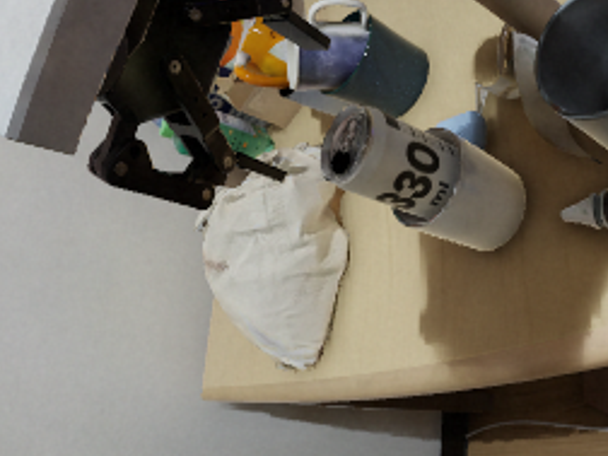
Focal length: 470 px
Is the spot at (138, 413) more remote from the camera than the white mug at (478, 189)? Yes.
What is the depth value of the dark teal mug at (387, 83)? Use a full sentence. The dark teal mug at (387, 83) appears at a camera distance of 18.6 inches.
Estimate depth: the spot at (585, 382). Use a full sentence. The camera is separated from the spot at (585, 382) by 35.9 inches.
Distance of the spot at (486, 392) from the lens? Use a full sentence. The spot at (486, 392) appears at a camera distance of 45.6 inches.
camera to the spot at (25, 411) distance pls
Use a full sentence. The spot at (25, 411) has a depth from the camera of 25.6 inches.
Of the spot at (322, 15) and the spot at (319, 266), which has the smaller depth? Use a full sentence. When the spot at (322, 15) and the spot at (319, 266) are compared by distance to the camera, the closer is the spot at (319, 266).
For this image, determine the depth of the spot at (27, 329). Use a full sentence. In camera coordinates, the spot at (27, 329) has a depth of 27.4 inches.
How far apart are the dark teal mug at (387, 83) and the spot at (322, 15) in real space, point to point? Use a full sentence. A string stretched from the dark teal mug at (387, 83) to the spot at (322, 15) would measure 15.9 inches.
